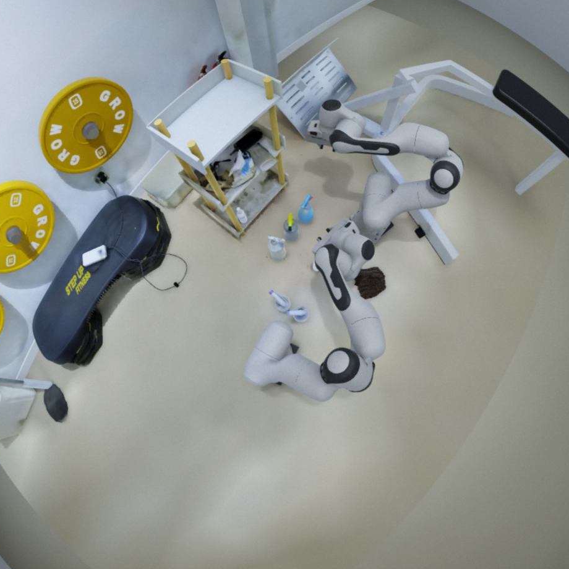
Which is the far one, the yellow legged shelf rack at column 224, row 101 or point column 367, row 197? point column 367, row 197
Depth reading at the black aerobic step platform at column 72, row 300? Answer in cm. 129.1 cm
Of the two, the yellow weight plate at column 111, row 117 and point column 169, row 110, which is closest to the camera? point column 169, row 110
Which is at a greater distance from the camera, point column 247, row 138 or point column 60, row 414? point column 60, row 414
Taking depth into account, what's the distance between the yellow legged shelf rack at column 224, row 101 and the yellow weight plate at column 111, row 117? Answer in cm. 55.4 cm
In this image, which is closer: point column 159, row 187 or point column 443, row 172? point column 443, row 172
